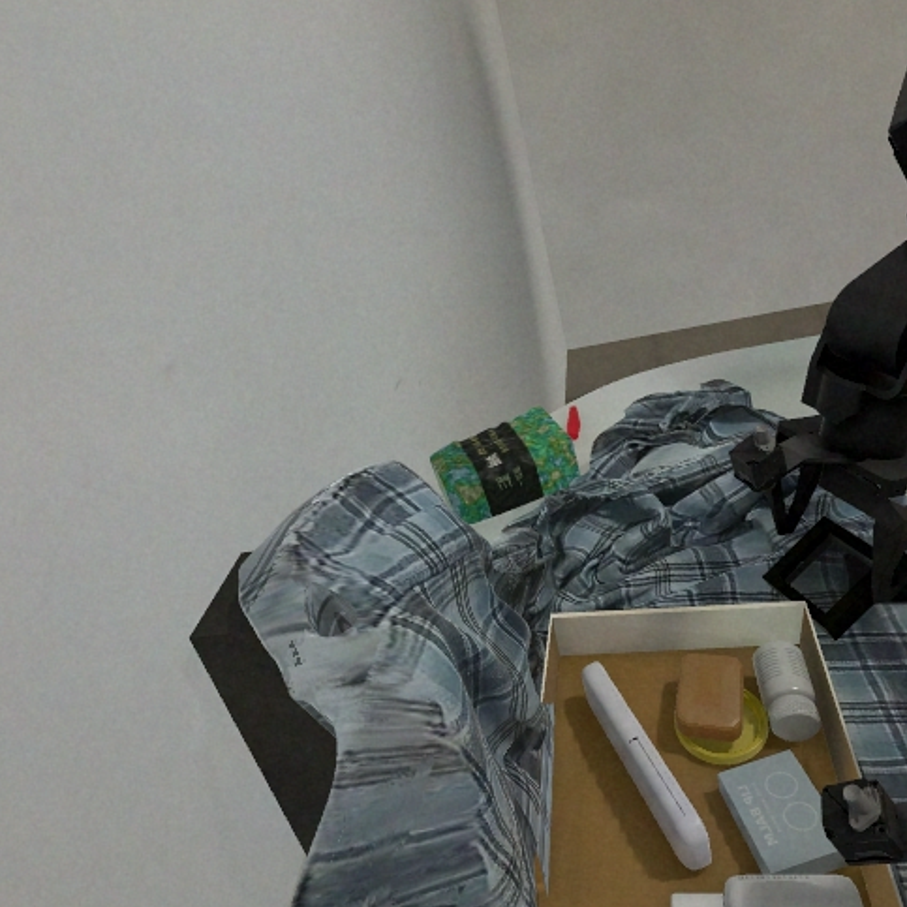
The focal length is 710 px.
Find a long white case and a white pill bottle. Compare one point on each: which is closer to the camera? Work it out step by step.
Long white case: at (676, 808), depth ≈ 39.8 cm
White pill bottle: at (784, 676), depth ≈ 46.1 cm
Compare the depths: 39.8 < 46.1
Closer: long white case
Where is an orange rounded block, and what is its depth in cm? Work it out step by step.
Location: (716, 714)
Edges: (708, 655), (708, 739)
Apparent size = 739 − 655 = 84 px
Physical size ≈ 5.9 cm
Distance = focal length × physical size ÷ apparent size = 710 × 5.9 ÷ 84 = 49.9 cm
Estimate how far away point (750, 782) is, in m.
0.42
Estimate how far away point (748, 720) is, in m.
0.48
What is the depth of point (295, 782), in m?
0.42
